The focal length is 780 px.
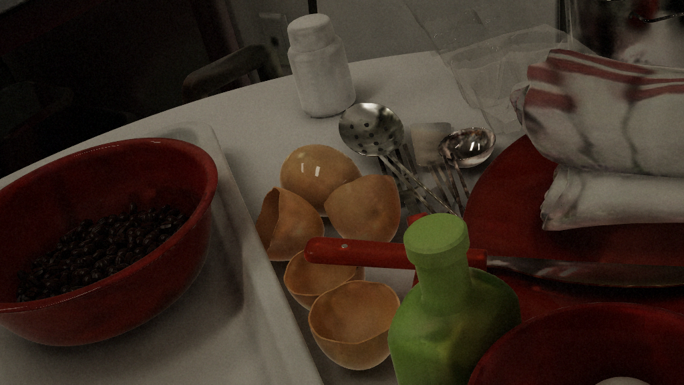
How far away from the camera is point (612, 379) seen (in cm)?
26.7

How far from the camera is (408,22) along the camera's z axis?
1192mm

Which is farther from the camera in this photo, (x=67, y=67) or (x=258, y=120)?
(x=67, y=67)

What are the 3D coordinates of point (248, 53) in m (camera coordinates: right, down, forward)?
(-0.149, -0.220, 1.234)

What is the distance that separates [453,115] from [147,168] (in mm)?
222

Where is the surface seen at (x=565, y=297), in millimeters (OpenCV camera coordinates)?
(108, 51, 375)

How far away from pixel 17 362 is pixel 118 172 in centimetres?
13.9

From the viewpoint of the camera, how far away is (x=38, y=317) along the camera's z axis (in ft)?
1.291

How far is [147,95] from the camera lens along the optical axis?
1.982 meters

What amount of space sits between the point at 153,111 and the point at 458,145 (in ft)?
5.262

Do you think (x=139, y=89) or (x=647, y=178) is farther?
(x=139, y=89)

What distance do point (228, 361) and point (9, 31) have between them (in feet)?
3.318

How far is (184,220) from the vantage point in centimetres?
48.6

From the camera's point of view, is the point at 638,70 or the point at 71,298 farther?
the point at 638,70

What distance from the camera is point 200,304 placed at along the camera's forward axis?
0.445 metres

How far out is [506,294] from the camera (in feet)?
0.905

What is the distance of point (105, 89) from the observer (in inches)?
82.21
